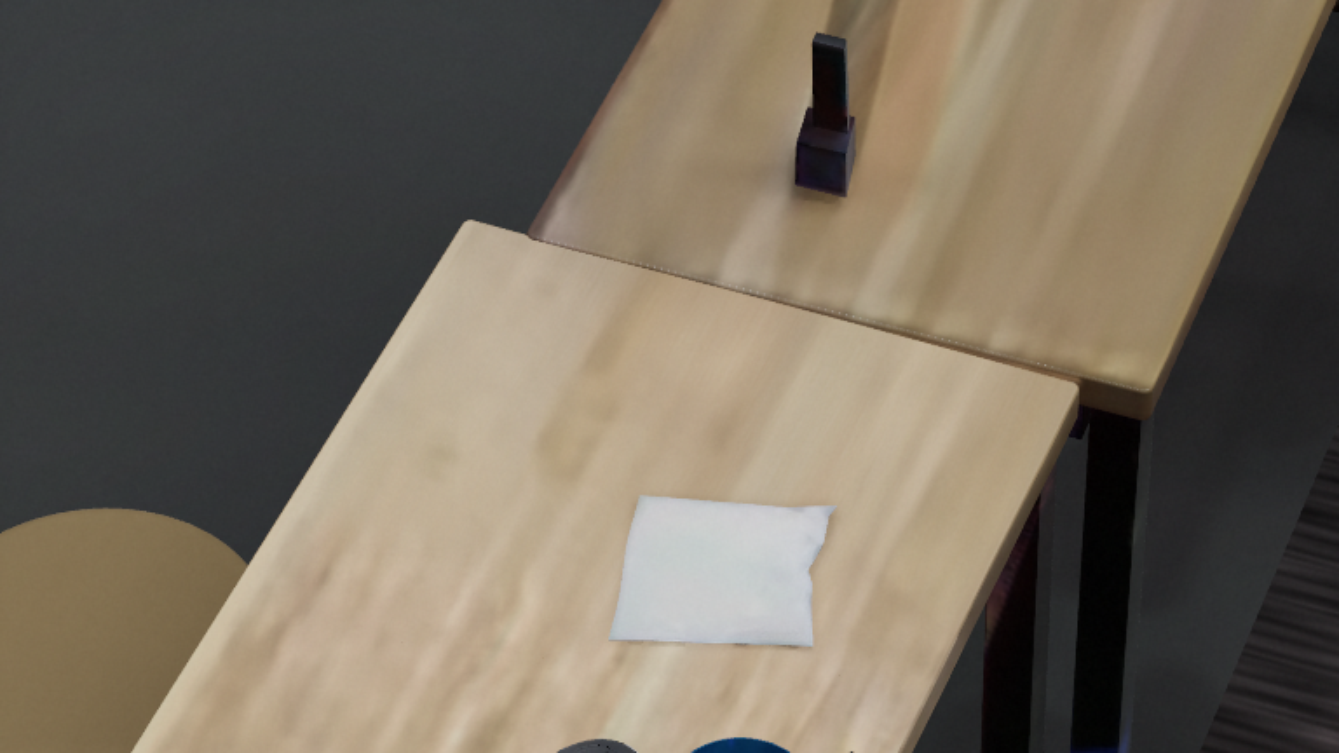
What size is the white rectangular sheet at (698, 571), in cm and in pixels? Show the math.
True span ≈ 16.2 cm
Endpoints: (622, 567), (810, 578)
Span in the image = √((810 − 622)² + (578 − 567)²) = 188 px
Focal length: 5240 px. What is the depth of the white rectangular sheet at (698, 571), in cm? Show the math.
Depth = focal length × true span ÷ span in the image = 5240 × 16.2 ÷ 188 = 451.5 cm
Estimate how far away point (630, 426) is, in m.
4.630
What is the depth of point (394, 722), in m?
4.390
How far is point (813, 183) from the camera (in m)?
4.831
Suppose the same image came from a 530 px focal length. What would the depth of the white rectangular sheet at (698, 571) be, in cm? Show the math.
Depth = focal length × true span ÷ span in the image = 530 × 16.2 ÷ 188 = 45.7 cm
